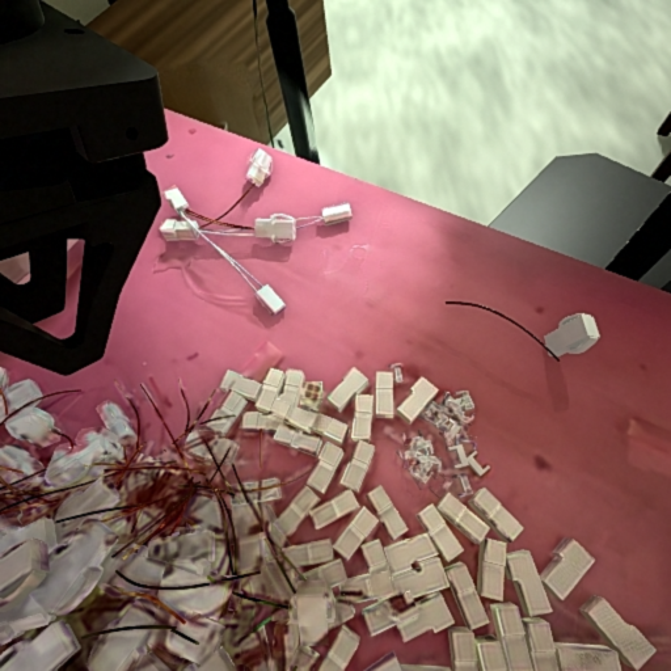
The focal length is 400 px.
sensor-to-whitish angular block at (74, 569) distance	0.148 meters
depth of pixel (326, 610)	0.179 meters
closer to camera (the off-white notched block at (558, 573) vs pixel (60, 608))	pixel (60, 608)
